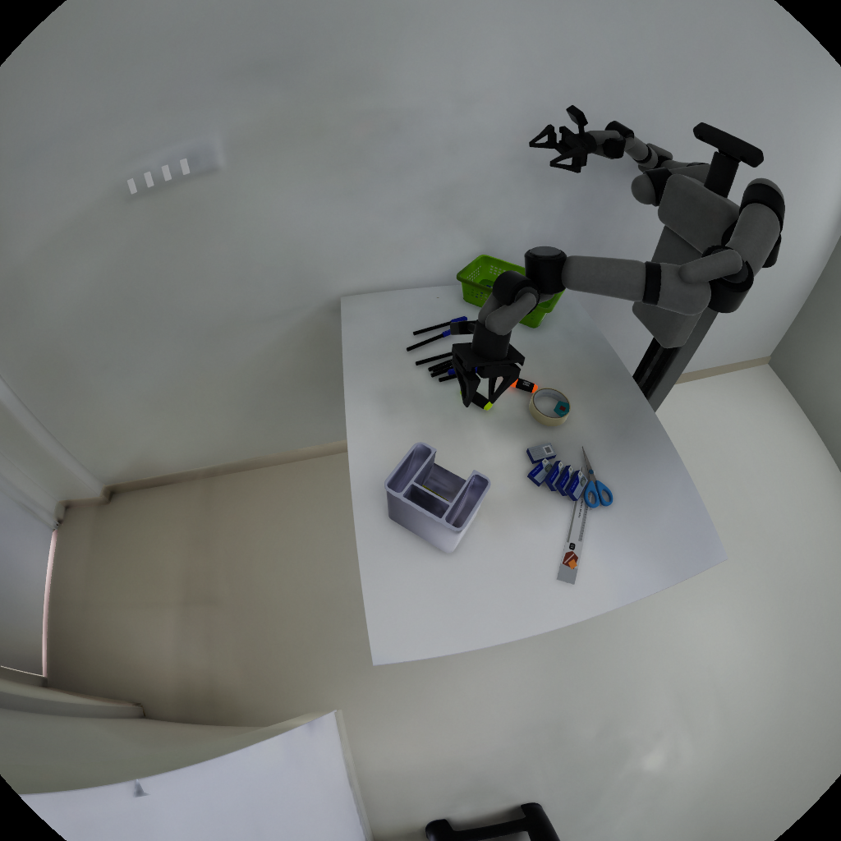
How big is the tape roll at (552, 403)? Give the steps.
True span: about 8.4 cm
Opposite edges: (531, 398), (568, 415)
Span in pixels = sqrt((568 - 531)^2 + (415 - 398)^2) = 41 px
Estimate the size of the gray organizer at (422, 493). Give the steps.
True span: about 14.1 cm
Opposite edges: (393, 470), (473, 519)
Span in pixels = sqrt((473 - 393)^2 + (519 - 470)^2) = 94 px
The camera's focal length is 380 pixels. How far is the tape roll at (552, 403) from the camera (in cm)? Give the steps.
Depth = focal length * true span / span in pixels = 380 * 8.4 / 41 = 77.9 cm
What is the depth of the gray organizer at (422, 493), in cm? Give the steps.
Depth = focal length * true span / span in pixels = 380 * 14.1 / 94 = 57.0 cm
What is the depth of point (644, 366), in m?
1.041
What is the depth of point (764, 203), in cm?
36.6
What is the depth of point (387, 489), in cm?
54.9
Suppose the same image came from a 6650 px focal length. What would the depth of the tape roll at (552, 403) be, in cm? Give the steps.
Depth = focal length * true span / span in pixels = 6650 * 8.4 / 41 = 1362.4 cm
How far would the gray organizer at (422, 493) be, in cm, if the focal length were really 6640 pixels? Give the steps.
Depth = focal length * true span / span in pixels = 6640 * 14.1 / 94 = 996.0 cm
